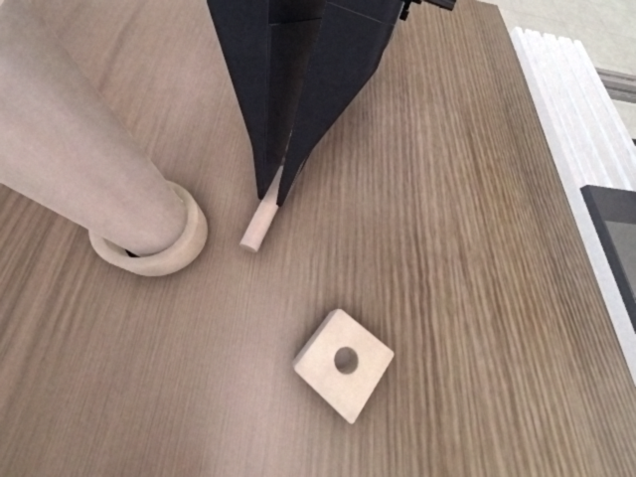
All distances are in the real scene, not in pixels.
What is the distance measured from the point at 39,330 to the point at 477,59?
33.1 centimetres

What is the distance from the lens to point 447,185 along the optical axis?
6.11 inches

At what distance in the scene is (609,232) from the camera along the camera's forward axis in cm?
16.8

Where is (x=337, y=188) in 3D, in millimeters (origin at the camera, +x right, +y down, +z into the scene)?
(11, -29, 143)

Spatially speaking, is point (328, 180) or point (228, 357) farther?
point (328, 180)

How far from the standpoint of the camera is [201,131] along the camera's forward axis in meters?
0.143

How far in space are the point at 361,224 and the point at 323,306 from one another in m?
0.050

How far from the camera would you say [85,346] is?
99 mm

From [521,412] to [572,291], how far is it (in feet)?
0.254

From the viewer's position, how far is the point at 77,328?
0.330ft

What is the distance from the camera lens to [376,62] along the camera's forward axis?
3.00 inches

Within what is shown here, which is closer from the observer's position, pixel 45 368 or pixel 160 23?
pixel 45 368

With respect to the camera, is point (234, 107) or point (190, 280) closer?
point (190, 280)

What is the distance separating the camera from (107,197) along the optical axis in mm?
66

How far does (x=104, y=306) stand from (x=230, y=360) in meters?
0.058

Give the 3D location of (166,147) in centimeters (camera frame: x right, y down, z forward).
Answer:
(-8.4, -5.0, 13.6)

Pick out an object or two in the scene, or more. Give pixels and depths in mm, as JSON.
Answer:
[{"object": "thin wooden stick", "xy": [270, 210], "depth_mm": 122}, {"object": "wooden ring", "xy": [118, 254], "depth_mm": 97}]

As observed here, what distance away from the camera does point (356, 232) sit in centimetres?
13.4
